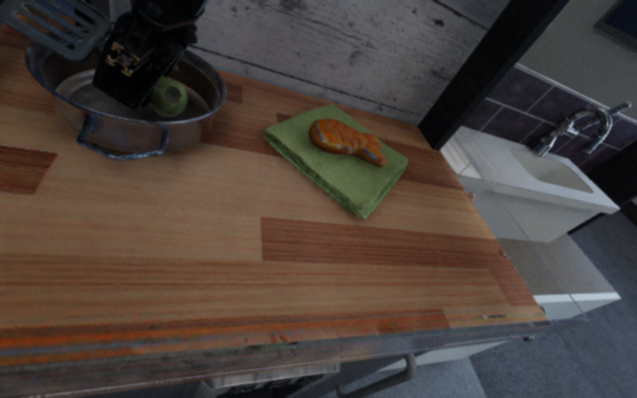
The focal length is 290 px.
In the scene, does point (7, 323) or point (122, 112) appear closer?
point (7, 323)

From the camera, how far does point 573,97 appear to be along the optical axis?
0.435 metres

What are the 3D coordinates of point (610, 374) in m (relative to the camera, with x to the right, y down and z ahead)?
(1.049, 0.631, 1.051)

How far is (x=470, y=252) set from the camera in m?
0.245

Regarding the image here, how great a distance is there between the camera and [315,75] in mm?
299

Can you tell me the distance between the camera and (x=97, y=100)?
0.191 meters

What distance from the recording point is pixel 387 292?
0.185 m

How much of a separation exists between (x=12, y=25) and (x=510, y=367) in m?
1.215

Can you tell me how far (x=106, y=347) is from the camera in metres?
0.114

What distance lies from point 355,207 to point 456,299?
0.310 feet

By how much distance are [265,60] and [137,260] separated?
0.217 meters

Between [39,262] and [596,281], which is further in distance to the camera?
[596,281]

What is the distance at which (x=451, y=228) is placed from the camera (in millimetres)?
257

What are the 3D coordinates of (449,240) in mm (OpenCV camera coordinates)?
(109, 35, 245)

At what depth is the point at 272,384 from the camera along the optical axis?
24.1cm

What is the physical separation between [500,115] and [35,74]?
1.672ft

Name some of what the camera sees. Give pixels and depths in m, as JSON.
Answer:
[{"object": "green handled utensil", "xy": [9, 7], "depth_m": 0.148}, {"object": "green cloth", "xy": [354, 189], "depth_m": 0.225}]
